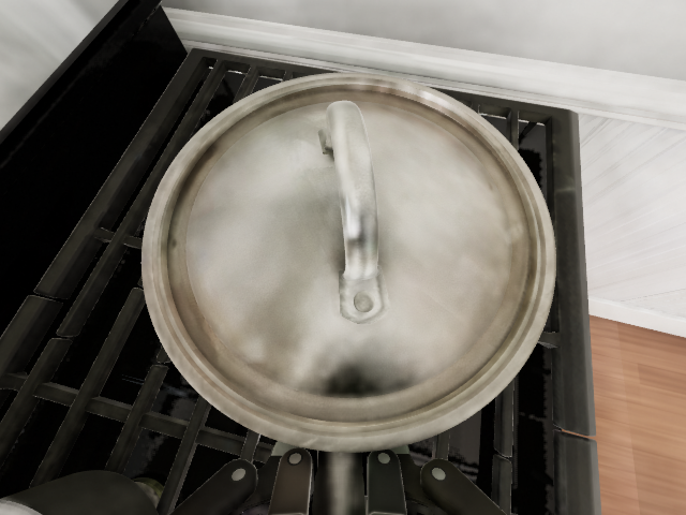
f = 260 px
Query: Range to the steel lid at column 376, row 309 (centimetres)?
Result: It's about 10 centimetres away.
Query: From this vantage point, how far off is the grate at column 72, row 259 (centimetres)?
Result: Close to 27 centimetres.
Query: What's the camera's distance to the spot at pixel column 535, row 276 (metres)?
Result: It's roughly 0.11 metres from the lens.
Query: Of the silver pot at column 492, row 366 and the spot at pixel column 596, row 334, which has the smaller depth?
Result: Going with the silver pot at column 492, row 366.
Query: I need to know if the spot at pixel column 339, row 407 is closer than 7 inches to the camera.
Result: Yes
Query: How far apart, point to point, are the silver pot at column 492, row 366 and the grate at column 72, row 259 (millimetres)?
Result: ~376 millimetres
